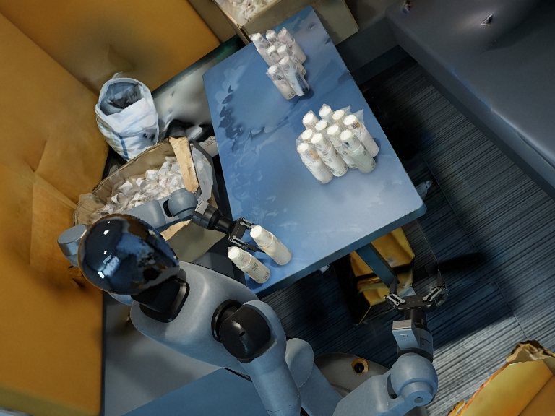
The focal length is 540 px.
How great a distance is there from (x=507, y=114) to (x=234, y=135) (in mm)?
1024

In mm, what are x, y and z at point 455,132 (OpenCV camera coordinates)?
(898, -381, 2726)

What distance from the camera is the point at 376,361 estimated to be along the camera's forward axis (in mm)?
2330

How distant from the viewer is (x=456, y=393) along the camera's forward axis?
6.890ft

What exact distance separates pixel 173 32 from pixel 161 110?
0.445 metres

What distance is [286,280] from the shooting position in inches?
66.70

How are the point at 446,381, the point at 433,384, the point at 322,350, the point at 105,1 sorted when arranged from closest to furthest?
the point at 433,384
the point at 446,381
the point at 322,350
the point at 105,1

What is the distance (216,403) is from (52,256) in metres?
0.917

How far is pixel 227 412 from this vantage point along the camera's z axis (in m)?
2.311

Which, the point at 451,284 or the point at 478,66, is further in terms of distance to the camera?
the point at 451,284

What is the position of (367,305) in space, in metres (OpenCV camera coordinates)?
(0.401, 0.437, 2.413)

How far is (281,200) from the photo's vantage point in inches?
73.27

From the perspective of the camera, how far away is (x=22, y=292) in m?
2.031

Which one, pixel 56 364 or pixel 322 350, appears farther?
pixel 322 350

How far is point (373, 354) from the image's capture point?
2352mm

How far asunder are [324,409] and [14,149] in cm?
177.4

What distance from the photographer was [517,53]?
203.7cm
